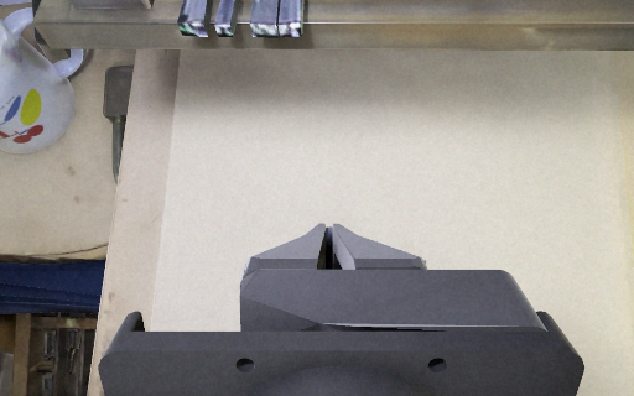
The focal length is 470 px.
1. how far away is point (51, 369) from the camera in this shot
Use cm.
Roughly 58.4 cm from the viewpoint.
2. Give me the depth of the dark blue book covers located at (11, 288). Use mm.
Estimated at 441 mm.
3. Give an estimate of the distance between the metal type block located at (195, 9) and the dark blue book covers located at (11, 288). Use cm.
That's roughly 41.5 cm.
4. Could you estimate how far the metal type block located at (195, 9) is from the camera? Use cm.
Approximately 14.1 cm.
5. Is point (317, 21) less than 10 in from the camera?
Yes.
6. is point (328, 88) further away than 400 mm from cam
No.
